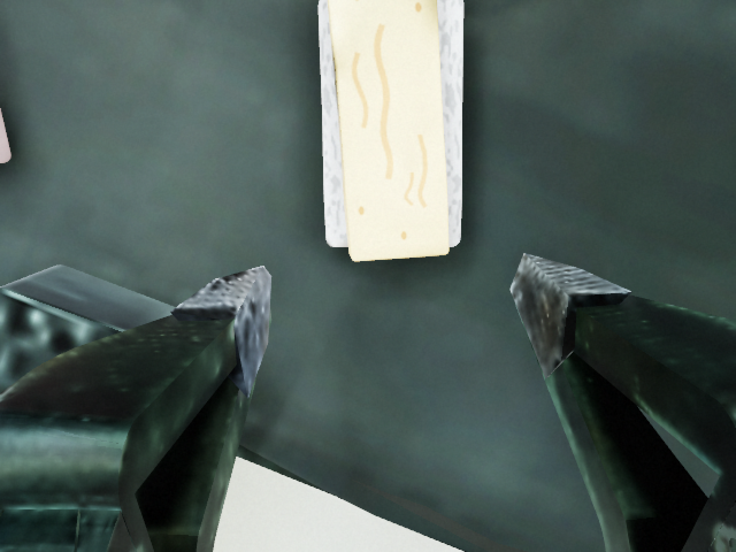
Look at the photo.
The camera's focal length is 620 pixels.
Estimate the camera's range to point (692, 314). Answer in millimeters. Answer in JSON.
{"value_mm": 103}
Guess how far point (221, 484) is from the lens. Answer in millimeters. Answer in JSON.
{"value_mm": 116}
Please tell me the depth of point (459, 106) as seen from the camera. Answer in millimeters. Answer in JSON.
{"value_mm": 161}
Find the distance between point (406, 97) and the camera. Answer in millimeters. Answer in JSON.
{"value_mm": 151}
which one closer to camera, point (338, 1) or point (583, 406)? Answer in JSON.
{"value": "point (583, 406)"}
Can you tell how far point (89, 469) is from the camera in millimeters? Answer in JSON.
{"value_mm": 75}
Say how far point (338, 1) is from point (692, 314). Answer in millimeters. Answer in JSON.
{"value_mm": 102}
